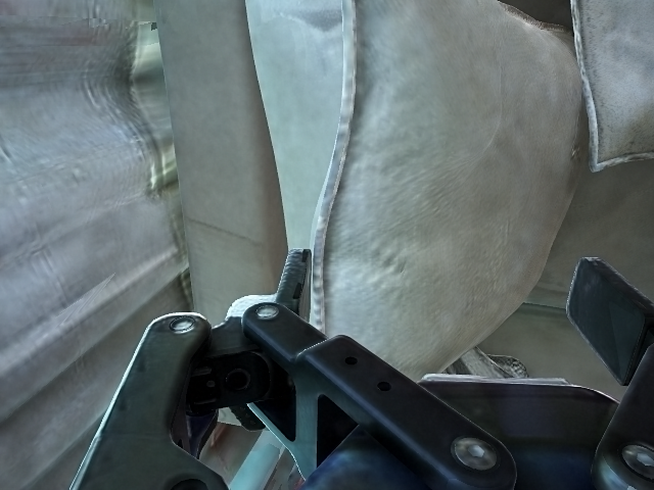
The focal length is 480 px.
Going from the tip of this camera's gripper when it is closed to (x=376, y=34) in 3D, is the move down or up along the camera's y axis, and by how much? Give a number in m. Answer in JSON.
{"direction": "up", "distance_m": 0.114}

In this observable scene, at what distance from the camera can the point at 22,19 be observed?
40.4 centimetres

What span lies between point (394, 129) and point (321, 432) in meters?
0.212

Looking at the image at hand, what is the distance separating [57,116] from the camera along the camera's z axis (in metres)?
0.488

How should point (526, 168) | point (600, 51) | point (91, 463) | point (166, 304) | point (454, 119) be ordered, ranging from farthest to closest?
1. point (166, 304)
2. point (600, 51)
3. point (526, 168)
4. point (454, 119)
5. point (91, 463)

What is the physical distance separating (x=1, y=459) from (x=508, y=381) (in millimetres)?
468

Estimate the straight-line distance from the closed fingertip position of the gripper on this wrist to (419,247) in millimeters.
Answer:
146

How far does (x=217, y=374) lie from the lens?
0.362 feet

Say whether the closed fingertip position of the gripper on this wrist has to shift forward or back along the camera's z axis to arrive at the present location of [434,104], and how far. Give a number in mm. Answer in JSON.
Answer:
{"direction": "forward", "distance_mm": 109}

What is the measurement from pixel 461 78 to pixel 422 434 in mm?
251

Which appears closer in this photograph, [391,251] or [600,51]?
[391,251]

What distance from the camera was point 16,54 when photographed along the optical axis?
42.2 cm

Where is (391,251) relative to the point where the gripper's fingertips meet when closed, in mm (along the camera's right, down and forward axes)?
(4, -2, 136)

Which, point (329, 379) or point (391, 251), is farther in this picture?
point (391, 251)

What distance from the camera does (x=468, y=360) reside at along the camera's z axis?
671 mm

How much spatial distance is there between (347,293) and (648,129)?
1.267 feet

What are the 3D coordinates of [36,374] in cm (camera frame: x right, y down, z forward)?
(-25.3, 11.2, 42.0)

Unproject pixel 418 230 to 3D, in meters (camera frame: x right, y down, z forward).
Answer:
(0.059, -0.010, 0.311)

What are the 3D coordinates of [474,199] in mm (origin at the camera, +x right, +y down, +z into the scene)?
(104, -32, 340)

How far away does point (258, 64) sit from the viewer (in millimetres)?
437

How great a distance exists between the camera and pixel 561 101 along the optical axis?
44.7cm

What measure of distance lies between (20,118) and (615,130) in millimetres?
575

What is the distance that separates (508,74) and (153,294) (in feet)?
1.489

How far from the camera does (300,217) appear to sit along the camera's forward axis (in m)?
0.489

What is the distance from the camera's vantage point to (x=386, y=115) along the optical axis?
272 mm

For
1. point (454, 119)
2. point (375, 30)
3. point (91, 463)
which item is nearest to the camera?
point (91, 463)
